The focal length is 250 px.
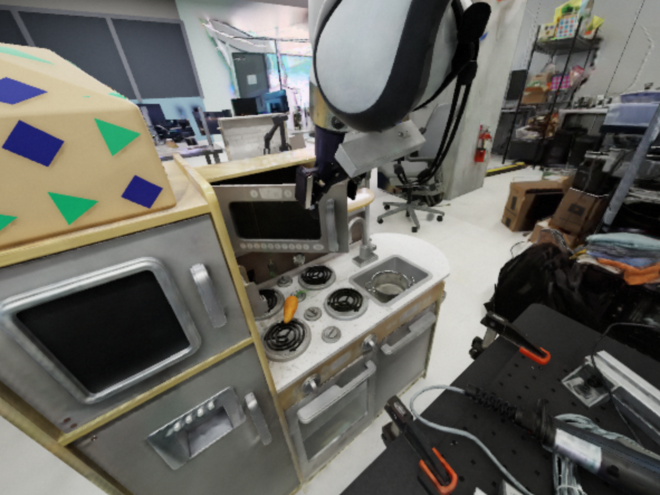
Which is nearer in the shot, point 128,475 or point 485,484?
point 485,484

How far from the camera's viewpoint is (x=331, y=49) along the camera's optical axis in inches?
6.69

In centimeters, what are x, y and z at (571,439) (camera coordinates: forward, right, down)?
(28.7, 28.1, 22.2)

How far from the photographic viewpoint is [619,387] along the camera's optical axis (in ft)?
1.092

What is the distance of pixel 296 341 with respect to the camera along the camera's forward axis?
2.146ft

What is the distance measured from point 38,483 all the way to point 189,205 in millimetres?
1360

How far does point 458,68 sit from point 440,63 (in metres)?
0.031

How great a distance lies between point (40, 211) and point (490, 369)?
2.071 feet

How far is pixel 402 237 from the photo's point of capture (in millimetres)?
1095

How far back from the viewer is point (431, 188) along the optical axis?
2.079 metres

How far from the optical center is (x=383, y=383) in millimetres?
911

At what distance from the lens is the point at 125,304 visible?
329 mm

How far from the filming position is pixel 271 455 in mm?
670

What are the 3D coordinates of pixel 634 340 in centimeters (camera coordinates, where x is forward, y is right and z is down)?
(100.4, 128.0, 38.5)

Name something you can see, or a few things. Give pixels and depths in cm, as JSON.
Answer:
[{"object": "oven door", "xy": [352, 409], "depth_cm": 85.1}, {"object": "dishwasher door", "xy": [413, 335], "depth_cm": 81.3}, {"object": "fridge door", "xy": [195, 447], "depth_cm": 51.5}, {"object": "toy appliance door", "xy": [65, 334], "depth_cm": 30.6}]

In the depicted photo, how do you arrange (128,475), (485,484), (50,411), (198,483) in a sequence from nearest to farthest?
(485,484)
(50,411)
(128,475)
(198,483)

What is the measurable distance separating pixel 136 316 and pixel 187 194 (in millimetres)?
175
